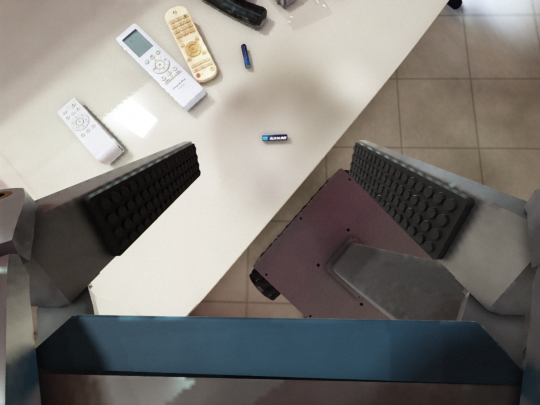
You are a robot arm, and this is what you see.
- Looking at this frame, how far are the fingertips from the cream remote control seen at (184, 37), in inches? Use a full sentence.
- The straight-line distance between the gripper tips and the cream remote control seen at (184, 37) is 14.6 in.
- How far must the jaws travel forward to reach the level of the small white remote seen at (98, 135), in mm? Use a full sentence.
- Looking down the gripper's axis, the fingertips are behind the small white remote seen at (98, 135) by 197 mm.
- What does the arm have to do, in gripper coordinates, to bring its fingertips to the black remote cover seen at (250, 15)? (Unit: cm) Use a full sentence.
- In the gripper frame, the offset from the fingertips to the black remote cover seen at (250, 15) is 4.8 cm to the left, 17.4 cm up and 35.3 cm forward.
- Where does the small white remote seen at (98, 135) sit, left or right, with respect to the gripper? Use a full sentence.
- The lateral correction needed for the small white remote seen at (98, 135) is to the left.
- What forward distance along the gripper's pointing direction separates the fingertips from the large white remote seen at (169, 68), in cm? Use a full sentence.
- The remaining forward travel before the fingers are even with the large white remote seen at (169, 68) is 26.8 cm.
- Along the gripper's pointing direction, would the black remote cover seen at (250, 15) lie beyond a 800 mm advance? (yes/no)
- No.
